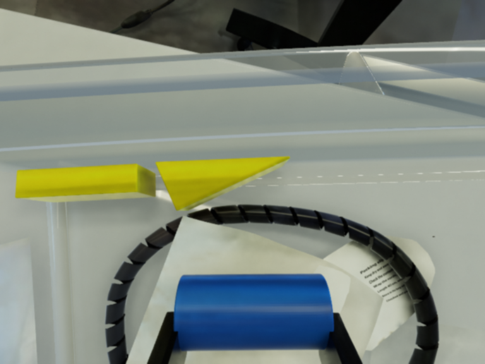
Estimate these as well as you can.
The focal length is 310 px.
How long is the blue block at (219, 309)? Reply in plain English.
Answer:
Measured end to end, the blue block at (219, 309) is approximately 5.9 cm.
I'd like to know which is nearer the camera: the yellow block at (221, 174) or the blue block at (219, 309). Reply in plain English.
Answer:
Of the yellow block at (221, 174) and the blue block at (219, 309), the shallower in depth is the blue block.
